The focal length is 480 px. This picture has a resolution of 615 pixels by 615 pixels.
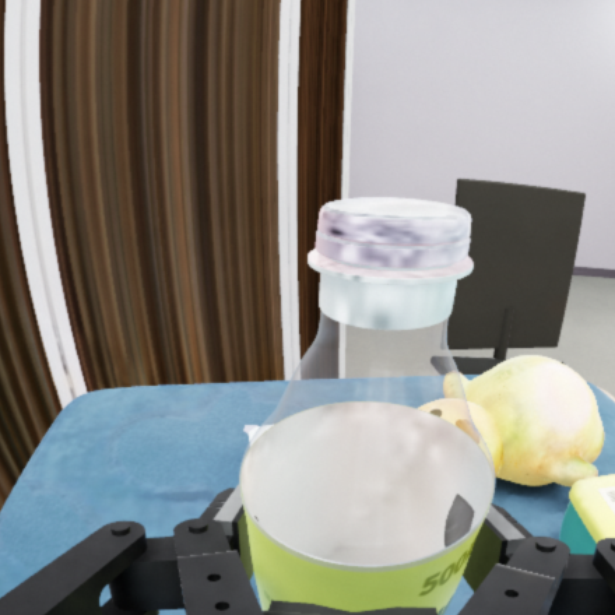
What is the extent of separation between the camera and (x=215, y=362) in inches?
42.78

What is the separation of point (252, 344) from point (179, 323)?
0.703 ft

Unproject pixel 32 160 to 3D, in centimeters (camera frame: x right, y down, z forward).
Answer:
(-45.9, -26.1, 69.9)

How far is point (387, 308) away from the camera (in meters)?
0.080

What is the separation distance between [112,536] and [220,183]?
0.940m

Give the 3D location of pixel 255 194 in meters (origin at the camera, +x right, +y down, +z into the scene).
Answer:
(-0.117, -0.248, 1.040)

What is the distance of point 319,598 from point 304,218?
3.698 ft

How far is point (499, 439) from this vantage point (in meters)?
0.372

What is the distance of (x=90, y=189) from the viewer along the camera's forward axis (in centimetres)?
79.3

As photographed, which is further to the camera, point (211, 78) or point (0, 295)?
point (211, 78)

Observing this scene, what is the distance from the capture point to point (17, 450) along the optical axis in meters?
0.771

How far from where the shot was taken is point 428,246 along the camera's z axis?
75mm

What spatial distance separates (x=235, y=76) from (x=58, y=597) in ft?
3.304

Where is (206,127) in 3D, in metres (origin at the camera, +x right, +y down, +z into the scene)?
(-0.207, -0.363, 0.914)

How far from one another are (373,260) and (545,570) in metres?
0.071

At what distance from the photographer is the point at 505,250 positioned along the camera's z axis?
112.9 centimetres

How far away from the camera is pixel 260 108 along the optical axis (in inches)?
38.70

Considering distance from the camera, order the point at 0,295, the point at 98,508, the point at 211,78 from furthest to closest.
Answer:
the point at 211,78
the point at 0,295
the point at 98,508

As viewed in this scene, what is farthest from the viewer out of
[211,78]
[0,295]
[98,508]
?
[211,78]

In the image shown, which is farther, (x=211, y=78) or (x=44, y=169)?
(x=211, y=78)

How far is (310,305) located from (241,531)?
1218 millimetres

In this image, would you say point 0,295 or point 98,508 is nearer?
point 98,508

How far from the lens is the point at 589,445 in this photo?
363 millimetres
